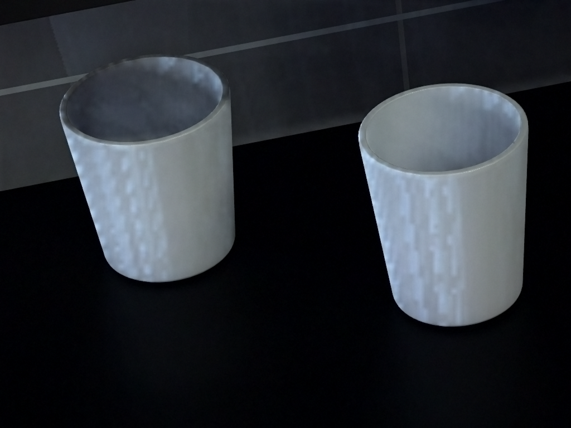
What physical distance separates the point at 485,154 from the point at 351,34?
15.9cm

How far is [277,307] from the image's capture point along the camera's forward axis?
3.887ft

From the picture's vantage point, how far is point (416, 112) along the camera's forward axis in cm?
115.8

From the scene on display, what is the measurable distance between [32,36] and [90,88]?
0.06 m

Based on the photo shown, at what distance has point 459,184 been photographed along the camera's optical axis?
109.2cm

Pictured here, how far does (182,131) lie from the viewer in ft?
3.79

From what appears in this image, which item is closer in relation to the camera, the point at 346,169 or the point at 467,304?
the point at 467,304

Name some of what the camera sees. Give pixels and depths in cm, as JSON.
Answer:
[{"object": "cup", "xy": [455, 150], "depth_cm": 117.1}]

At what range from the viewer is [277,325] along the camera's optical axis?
3.846ft

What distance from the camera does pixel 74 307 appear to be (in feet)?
3.95

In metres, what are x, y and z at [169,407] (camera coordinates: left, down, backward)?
(0.058, 0.096, -1.127)

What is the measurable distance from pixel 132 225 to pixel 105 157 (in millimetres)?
46

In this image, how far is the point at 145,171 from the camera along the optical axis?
116.2 cm

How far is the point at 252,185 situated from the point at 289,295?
0.357 ft

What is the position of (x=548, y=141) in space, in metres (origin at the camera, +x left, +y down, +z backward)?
(-0.149, -0.041, -1.284)

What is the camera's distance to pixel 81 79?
47.66 inches

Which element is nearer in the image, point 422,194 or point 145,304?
point 422,194
